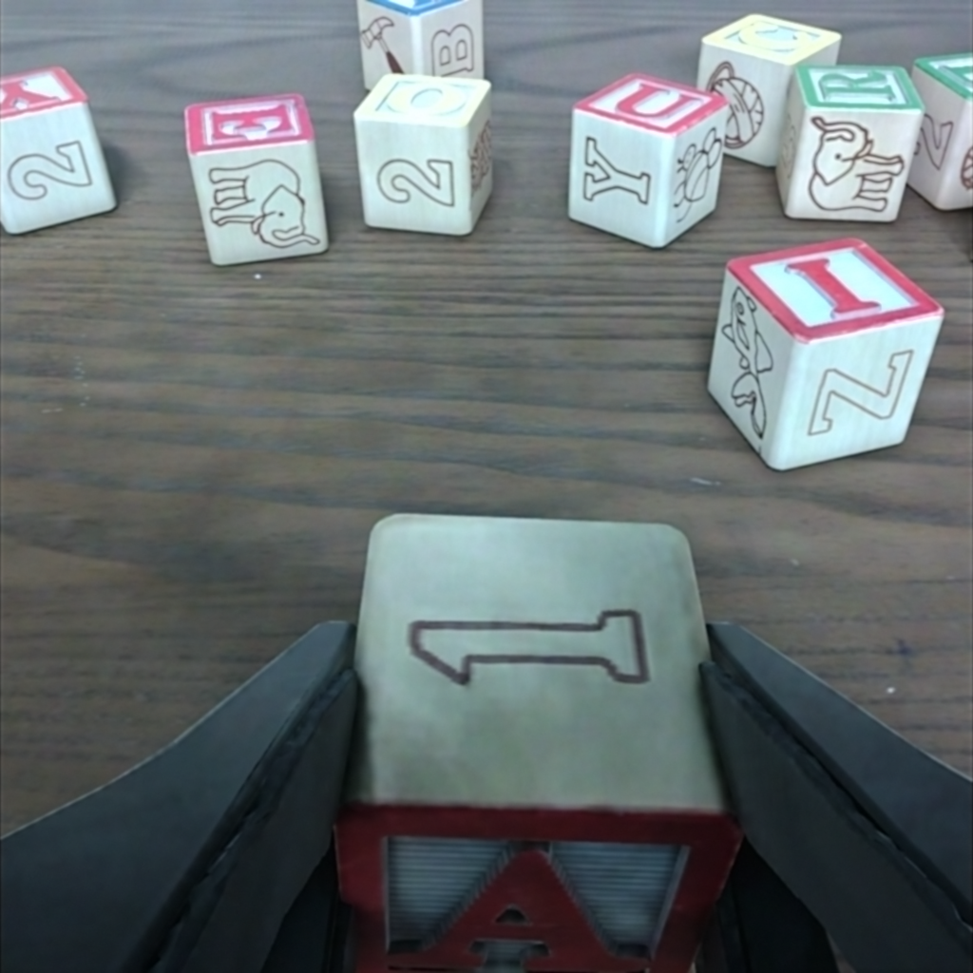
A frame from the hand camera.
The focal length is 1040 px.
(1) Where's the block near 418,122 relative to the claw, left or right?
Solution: Left, judging by the image.
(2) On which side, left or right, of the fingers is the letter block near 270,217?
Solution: That's left.
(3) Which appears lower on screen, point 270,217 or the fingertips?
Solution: In the 2D image, the fingertips appear lower than point 270,217.
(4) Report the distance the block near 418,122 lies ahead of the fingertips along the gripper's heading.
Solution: Something like 192 mm.
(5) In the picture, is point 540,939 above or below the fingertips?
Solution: Point 540,939 appears below the fingertips in the picture.
